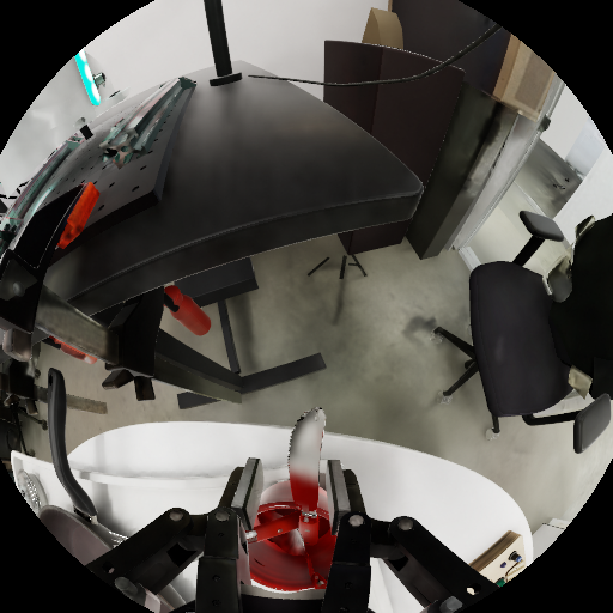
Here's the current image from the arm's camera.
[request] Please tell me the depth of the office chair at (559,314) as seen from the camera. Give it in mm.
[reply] 482 mm.
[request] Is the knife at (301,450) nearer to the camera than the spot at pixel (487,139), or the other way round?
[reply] The knife at (301,450).
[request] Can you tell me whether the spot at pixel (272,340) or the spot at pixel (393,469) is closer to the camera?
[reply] The spot at pixel (393,469).
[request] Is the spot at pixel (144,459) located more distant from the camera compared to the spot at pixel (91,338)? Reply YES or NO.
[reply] YES.
